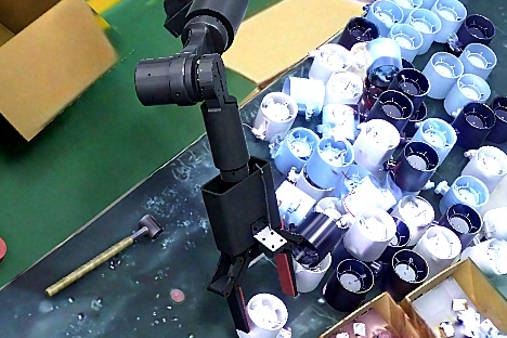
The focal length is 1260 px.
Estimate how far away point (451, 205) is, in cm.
186.8
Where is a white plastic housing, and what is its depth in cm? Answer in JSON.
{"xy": [270, 325], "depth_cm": 170.8}
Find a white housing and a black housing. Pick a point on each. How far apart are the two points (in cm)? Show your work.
White housing: pixel (376, 144), depth ≈ 186.5 cm
Black housing: pixel (343, 285), depth ≈ 177.1 cm
Offset across the image ≈ 20.8 cm
Depth offset = 186.5 − 177.1 = 9.4 cm
Straight-line distance = √(offset across the image² + depth offset²) = √(20.8² + 9.4²) = 22.8 cm
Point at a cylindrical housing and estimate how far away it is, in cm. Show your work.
Position in the image: (375, 65)
Edges: (367, 79), (395, 41)
Size in pixels = √((395 − 367)² + (79 − 41)²) = 47 px
Real size ≈ 7.4 cm
Distance from the camera = focal length × real size ÷ size in pixels = 1260 × 7.4 ÷ 47 = 198.4 cm
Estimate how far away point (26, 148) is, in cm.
273.8
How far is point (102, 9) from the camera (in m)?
3.027
